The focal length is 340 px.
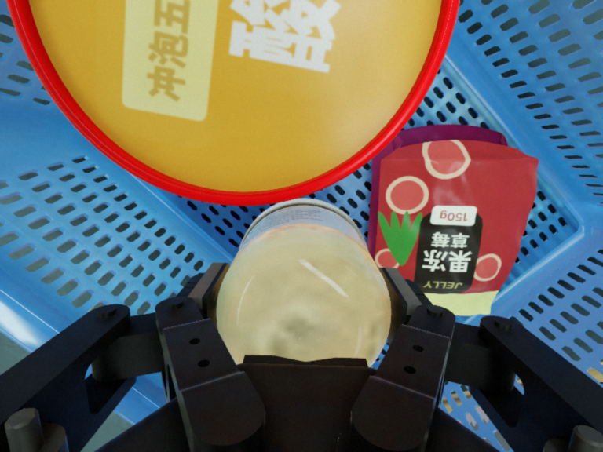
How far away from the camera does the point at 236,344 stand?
119 mm

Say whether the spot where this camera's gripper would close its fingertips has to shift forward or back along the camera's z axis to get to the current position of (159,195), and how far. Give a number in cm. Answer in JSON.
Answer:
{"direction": "forward", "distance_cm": 6.5}

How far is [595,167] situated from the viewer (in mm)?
187

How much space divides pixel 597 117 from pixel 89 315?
0.229 m

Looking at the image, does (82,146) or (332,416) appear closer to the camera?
(332,416)

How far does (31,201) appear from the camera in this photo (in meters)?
0.157

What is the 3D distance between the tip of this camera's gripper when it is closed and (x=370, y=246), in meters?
0.078

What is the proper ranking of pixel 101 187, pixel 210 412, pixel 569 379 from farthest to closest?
pixel 101 187 → pixel 569 379 → pixel 210 412

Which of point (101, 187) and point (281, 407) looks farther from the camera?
point (101, 187)

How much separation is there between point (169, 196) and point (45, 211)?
0.069 m

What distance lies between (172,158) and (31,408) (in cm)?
6.7

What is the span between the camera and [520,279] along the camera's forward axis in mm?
233

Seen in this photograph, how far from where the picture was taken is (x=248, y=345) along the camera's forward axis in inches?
4.65

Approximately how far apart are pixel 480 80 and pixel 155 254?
9.19 inches

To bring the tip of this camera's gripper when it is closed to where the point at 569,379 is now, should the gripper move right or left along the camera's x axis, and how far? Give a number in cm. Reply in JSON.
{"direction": "right", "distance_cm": 6.1}

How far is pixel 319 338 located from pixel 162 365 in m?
0.051

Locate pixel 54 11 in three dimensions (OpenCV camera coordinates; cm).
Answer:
(-6.6, -5.8, 9.1)

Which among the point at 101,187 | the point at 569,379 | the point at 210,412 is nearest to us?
the point at 210,412

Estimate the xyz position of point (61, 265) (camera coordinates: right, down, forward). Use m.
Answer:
(-0.105, 0.017, 0.148)

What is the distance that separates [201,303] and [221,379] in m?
0.053

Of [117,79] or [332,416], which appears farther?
[117,79]

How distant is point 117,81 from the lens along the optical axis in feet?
0.313

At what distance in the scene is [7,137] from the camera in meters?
0.163

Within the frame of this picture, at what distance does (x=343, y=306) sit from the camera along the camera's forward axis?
114 mm

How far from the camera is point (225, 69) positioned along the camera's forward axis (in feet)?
0.310

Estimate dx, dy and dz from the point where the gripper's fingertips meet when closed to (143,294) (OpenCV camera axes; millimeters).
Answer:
(-81, 8, 18)

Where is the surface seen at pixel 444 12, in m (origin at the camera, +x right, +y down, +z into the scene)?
(0.037, -0.056, 0.088)
